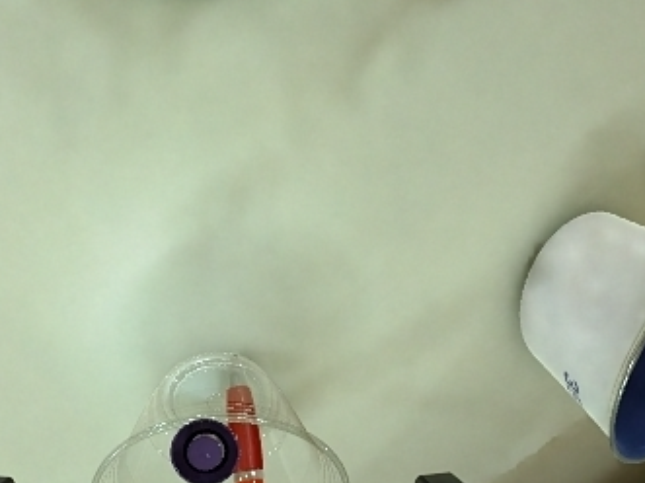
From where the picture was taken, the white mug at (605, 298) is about 0.185 m away.
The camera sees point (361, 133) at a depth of 0.201 m.
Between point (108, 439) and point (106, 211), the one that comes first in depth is point (106, 211).
